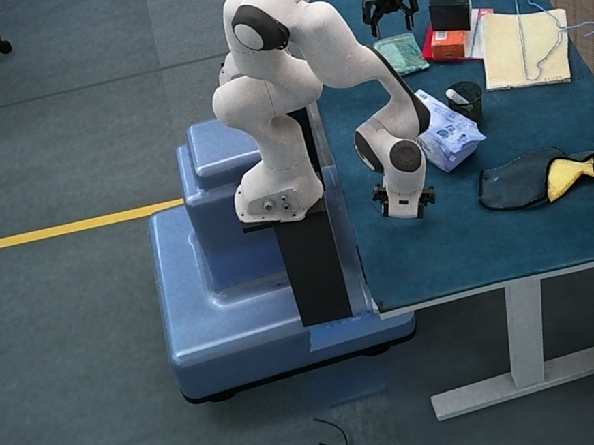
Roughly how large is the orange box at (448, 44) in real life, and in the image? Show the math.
Actual size ≈ 9.1 cm
Opposite edges: (431, 45), (465, 44)
Size in pixels = √((465 − 431)² + (45 − 44)²) = 34 px
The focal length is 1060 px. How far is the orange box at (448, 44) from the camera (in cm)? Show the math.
Distance from the camera = focal length × actual size / size in pixels = 1060 × 9.1 / 34 = 283.7 cm
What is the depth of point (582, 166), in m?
2.516
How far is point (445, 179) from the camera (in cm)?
261.8
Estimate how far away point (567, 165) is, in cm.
252.7
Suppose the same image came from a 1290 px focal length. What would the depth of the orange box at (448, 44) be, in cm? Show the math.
Distance from the camera = focal length × actual size / size in pixels = 1290 × 9.1 / 34 = 345.3 cm
